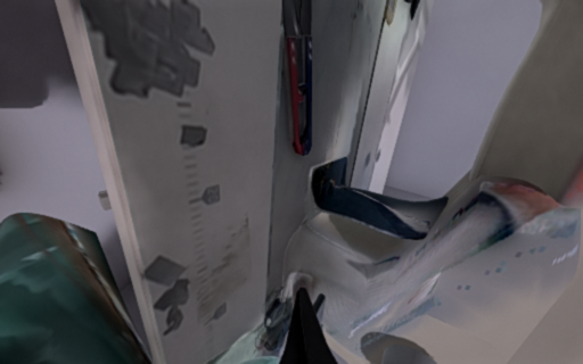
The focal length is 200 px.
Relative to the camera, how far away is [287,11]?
122 millimetres

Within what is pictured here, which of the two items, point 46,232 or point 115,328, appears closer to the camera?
point 115,328

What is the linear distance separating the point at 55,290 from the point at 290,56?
246 mm

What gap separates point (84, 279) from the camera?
0.157 metres

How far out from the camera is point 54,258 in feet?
0.543

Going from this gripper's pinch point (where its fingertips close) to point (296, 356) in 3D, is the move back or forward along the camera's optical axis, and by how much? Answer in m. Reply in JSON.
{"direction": "back", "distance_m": 0.038}

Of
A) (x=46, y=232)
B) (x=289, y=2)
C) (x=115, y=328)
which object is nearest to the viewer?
(x=289, y=2)

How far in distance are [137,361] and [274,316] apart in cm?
12.0

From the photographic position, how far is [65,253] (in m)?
0.172

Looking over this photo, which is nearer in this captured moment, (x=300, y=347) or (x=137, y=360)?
(x=300, y=347)

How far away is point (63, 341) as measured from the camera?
149 millimetres

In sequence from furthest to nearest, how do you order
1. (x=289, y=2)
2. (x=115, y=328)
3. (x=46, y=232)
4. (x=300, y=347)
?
(x=46, y=232), (x=115, y=328), (x=289, y=2), (x=300, y=347)

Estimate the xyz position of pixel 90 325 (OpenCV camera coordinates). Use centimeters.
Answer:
(-14.5, 10.4, 14.2)

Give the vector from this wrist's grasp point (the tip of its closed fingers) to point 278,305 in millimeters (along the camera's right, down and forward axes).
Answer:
(-20, 76, 114)

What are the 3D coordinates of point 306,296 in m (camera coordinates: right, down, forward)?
(0.007, 0.054, 0.093)

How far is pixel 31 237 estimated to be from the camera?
0.568ft

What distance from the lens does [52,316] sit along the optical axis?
0.490ft

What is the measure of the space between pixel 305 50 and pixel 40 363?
0.320m

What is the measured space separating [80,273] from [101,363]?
0.069 metres

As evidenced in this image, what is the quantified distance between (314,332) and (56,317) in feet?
0.675

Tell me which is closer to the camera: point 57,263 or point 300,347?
point 300,347

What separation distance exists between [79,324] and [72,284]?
0.029 meters

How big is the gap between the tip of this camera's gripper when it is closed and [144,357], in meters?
0.136

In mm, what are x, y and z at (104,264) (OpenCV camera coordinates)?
(-170, 75, 180)

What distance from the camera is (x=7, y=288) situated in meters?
0.161

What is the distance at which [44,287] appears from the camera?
6.07 inches

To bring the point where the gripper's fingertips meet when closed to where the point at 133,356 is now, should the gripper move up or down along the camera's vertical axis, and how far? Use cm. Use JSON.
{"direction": "down", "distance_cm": 6.4}
